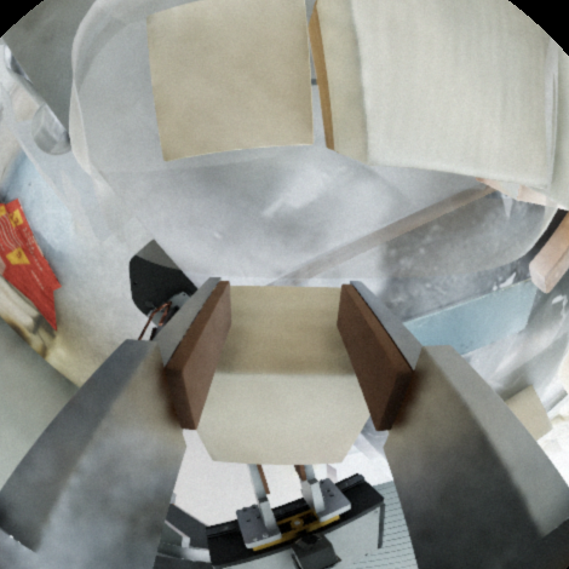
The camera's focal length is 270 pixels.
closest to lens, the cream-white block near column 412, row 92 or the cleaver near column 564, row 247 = The cream-white block
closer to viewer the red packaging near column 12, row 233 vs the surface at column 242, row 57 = The surface at column 242, row 57
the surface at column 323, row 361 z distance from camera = 8.0 cm
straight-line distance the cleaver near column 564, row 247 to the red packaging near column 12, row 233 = 186.5 cm
